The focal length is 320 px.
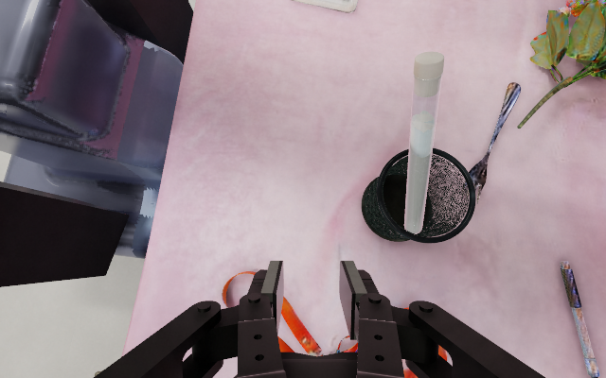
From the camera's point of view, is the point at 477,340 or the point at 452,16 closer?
the point at 477,340

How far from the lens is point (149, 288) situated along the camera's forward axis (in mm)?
376

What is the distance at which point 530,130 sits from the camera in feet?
1.34

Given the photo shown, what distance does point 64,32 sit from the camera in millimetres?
452

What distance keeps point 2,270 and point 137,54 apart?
1.389 feet

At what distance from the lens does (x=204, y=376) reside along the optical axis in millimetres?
115

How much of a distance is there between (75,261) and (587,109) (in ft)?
2.79

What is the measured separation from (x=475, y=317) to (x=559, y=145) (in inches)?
9.54

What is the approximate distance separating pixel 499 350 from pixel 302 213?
0.30 m

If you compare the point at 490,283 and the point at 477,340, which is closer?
the point at 477,340

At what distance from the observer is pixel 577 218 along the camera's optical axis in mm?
386

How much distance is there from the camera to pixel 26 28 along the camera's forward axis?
0.42 m

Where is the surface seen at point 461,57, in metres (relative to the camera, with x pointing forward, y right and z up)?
(0.431, 0.214, 0.178)

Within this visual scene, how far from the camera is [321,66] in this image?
1.412 feet

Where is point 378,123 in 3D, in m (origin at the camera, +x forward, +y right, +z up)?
(0.413, 0.097, 0.085)

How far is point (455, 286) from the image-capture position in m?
0.37

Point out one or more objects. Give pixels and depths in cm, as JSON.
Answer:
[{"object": "slender cylinder", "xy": [424, 88], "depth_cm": 23.7}, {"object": "fork", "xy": [511, 90], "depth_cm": 41.8}, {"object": "black mesh holder", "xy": [392, 182], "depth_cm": 39.4}, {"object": "orange lanyard", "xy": [290, 313], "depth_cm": 36.5}, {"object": "artificial flower bouquet", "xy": [581, 42], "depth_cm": 38.7}]

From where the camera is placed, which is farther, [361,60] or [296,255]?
[361,60]
